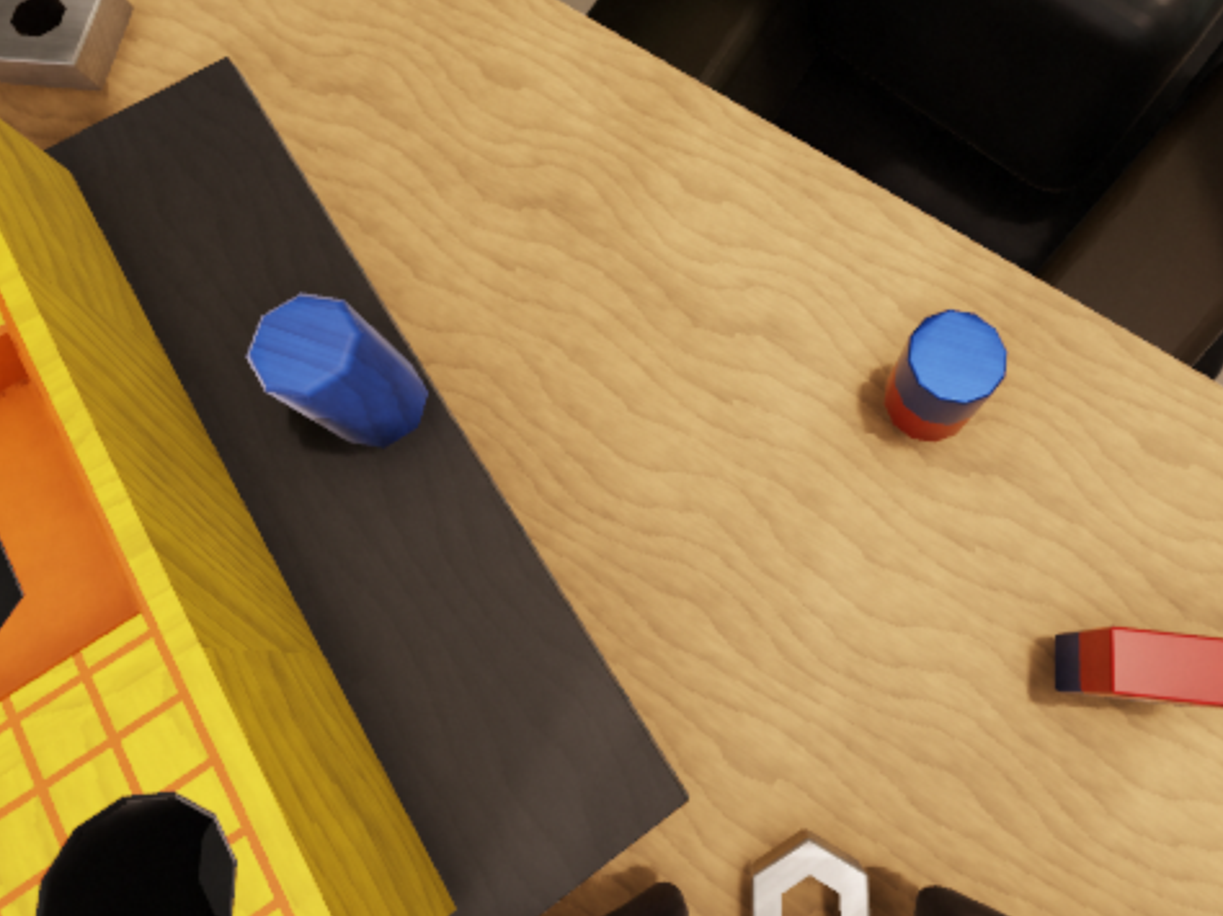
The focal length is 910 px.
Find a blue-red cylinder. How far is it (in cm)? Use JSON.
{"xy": [955, 383], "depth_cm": 18.1}
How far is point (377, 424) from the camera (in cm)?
15.2
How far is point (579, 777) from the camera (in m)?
0.144
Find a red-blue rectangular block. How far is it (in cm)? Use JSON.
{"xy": [1216, 659], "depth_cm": 16.4}
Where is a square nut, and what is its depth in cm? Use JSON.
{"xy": [76, 47], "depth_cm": 23.0}
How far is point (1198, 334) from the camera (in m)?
0.422
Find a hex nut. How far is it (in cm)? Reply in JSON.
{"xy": [772, 868], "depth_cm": 17.0}
